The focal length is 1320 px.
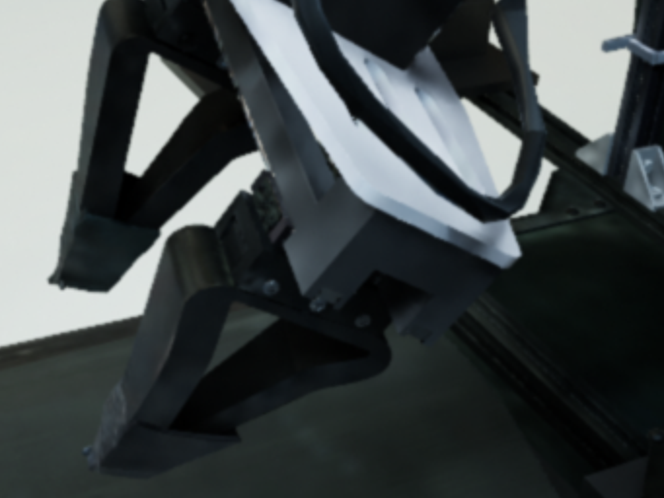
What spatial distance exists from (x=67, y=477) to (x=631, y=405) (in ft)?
0.904

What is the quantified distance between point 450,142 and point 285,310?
5.1 centimetres

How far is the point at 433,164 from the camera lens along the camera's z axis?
0.713 ft

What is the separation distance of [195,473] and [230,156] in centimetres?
26.0

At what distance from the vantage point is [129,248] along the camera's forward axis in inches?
14.25

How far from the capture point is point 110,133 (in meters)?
0.339

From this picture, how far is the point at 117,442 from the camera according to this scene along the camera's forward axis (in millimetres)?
303

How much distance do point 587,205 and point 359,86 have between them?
631mm

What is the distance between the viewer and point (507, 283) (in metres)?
0.738

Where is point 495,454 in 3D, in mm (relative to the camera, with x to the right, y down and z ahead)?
(76, 95, 608)

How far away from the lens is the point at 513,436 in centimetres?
62.0

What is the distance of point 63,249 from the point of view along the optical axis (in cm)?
35.9

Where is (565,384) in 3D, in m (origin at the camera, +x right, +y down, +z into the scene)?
(0.113, 0.065, 0.635)

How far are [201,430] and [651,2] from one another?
0.529 metres

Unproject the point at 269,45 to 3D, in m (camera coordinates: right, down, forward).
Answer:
(-0.012, -0.039, 0.253)

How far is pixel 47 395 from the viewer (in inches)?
24.40

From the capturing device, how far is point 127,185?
36.4 centimetres
